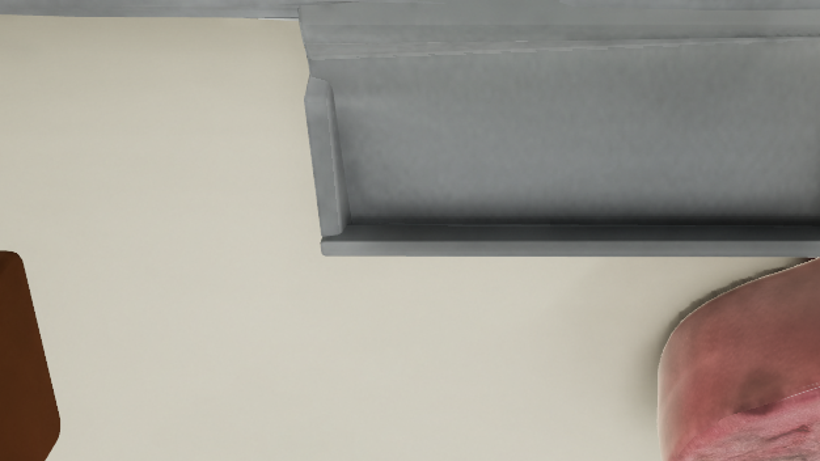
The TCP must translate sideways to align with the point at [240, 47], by 3 centimetres left.
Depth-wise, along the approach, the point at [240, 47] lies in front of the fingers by 5 centimetres.
